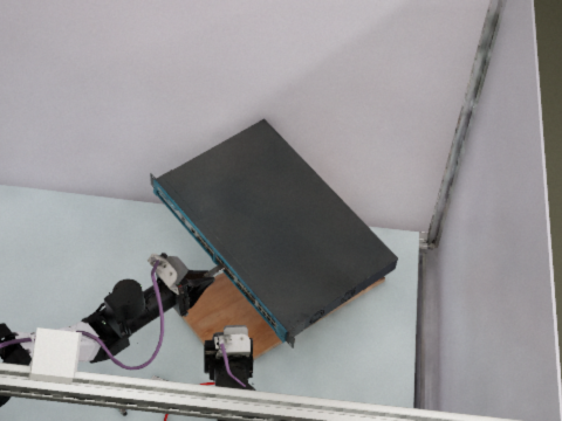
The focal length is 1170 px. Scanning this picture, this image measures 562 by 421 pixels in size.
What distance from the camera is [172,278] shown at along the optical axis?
2.172 metres

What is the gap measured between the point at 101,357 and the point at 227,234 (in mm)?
360

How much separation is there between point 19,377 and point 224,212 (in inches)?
39.96

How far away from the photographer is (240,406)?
1.393 m

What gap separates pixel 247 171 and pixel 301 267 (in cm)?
25.7

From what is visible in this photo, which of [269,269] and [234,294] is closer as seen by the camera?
[269,269]

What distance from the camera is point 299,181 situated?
2.443 meters

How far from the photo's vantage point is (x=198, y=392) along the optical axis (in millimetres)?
1402

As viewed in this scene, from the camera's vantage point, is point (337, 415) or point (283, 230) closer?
point (337, 415)

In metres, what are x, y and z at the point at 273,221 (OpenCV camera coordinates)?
(-0.015, 0.023, 2.381)

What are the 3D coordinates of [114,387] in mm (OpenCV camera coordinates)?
(-201, 213, 1409)

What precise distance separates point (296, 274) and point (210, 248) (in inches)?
7.29

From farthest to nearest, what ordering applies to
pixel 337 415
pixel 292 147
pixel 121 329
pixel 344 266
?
pixel 292 147 > pixel 344 266 > pixel 121 329 > pixel 337 415

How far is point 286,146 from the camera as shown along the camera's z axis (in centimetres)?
249.4

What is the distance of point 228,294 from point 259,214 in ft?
1.012

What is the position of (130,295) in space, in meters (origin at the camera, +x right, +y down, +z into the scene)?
(-0.277, 0.157, 2.159)

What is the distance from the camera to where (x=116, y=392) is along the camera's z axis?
1395mm

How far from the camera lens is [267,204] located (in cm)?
240.5

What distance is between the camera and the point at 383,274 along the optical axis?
236.0 centimetres

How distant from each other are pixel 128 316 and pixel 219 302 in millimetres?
455

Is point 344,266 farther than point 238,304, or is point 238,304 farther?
point 238,304

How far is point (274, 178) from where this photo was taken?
8.018ft

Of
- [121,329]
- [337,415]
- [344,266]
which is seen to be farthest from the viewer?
[344,266]
